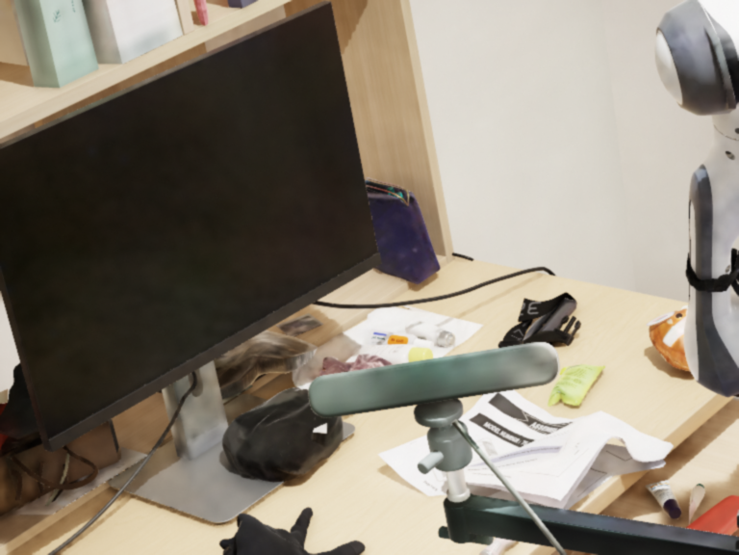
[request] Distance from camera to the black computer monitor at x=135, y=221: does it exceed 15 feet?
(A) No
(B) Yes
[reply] (A) No
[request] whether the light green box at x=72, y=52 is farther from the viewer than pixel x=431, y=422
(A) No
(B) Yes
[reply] (B) Yes
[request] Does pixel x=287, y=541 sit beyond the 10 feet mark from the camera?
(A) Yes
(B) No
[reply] (B) No
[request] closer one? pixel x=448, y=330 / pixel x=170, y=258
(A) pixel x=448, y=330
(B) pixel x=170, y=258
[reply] (B) pixel x=170, y=258
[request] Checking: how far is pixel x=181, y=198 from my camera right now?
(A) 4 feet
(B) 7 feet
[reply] (B) 7 feet
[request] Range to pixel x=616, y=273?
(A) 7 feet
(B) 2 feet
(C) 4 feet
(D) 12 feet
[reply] (D) 12 feet
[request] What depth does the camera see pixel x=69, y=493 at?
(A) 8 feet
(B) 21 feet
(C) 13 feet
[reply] (A) 8 feet
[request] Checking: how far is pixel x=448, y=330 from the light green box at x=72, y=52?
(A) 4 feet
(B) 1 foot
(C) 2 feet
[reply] (C) 2 feet
